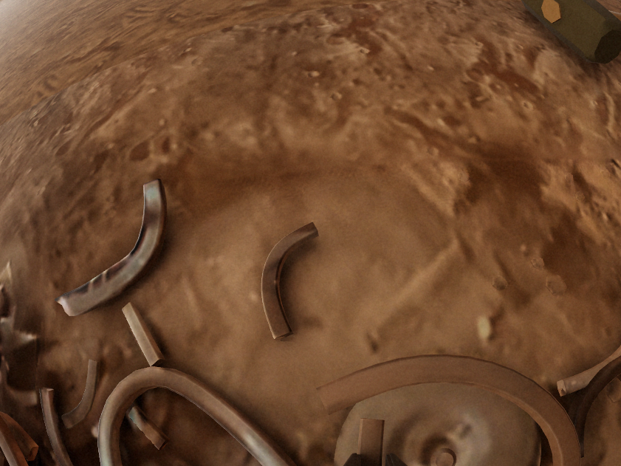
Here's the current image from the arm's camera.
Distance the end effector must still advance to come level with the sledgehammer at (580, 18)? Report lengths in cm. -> ~22.8 cm.
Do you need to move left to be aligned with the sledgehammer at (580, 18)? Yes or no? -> No.
